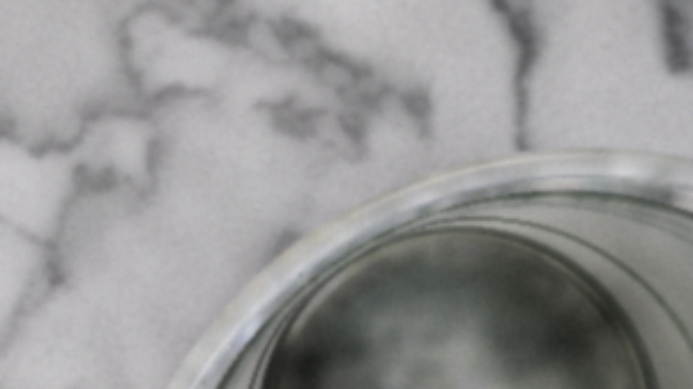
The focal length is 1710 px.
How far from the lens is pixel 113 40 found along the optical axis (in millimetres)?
287

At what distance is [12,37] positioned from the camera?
0.938 feet

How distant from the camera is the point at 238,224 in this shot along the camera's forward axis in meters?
0.29

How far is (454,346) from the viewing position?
28.7 cm

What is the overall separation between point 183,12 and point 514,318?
0.07 meters

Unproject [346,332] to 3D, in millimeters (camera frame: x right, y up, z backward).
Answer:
(0, -23, -288)

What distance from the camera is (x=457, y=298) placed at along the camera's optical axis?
11.33 inches

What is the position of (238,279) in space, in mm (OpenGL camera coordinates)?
(-18, -14, -289)

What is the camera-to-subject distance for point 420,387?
0.29m

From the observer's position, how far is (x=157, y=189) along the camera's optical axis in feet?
0.94

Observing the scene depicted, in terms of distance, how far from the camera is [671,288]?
248 millimetres

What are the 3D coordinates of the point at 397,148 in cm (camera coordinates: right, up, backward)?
(0.8, 0.8, -29.0)

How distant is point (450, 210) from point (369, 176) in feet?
0.34

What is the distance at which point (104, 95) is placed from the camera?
28.7 centimetres
